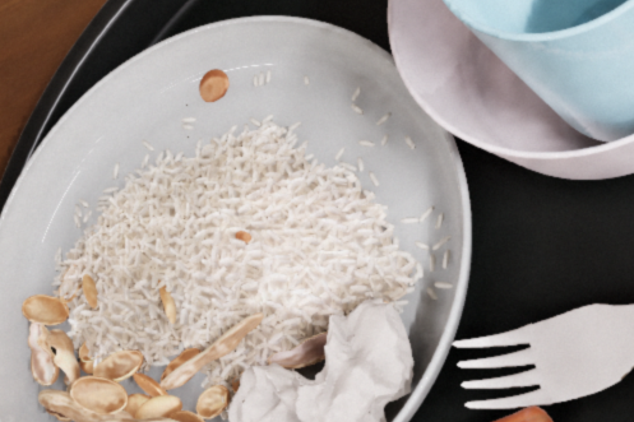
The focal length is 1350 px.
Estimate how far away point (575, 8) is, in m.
0.436
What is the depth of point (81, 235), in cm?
49.7
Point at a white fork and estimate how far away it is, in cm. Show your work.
Position in the image: (628, 333)
Edges: (558, 315), (580, 397)
Apparent size = √((580 − 558)² + (397 − 315)²) = 85 px
Actual size ≈ 2.6 cm
Distance = focal length × actual size / apparent size = 1350 × 2.6 / 85 = 41.3 cm
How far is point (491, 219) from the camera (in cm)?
43.7
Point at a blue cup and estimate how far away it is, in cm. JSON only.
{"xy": [610, 22], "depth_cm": 34.2}
